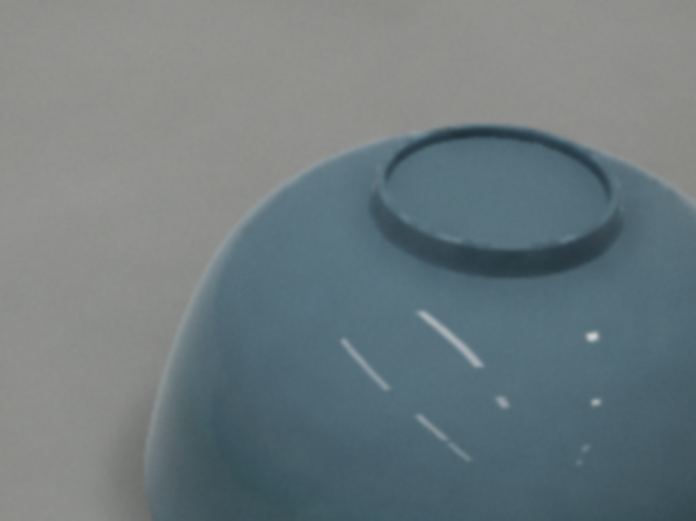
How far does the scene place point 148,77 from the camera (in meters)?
0.49

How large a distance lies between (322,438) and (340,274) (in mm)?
33

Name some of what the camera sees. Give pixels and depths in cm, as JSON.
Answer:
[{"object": "blue bowl", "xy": [575, 517], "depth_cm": 26.4}]

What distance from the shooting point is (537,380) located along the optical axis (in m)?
0.27

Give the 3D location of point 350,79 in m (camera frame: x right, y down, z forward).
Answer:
(0.000, -0.060, 0.493)

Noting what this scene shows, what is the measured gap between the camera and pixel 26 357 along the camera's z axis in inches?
14.38

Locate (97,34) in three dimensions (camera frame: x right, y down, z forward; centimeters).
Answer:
(-9.0, -8.1, 51.8)

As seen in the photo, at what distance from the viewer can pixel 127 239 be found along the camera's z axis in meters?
0.41

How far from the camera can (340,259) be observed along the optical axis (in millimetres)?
286

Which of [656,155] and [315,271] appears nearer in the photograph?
[315,271]

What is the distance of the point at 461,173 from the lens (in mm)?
303

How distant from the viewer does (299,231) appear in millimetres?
297

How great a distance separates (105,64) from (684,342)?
0.912 ft

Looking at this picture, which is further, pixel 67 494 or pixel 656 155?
pixel 656 155

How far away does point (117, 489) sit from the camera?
1.073 ft

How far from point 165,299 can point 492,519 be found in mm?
150

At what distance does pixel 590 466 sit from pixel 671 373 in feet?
0.08

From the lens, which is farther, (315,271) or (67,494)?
(67,494)
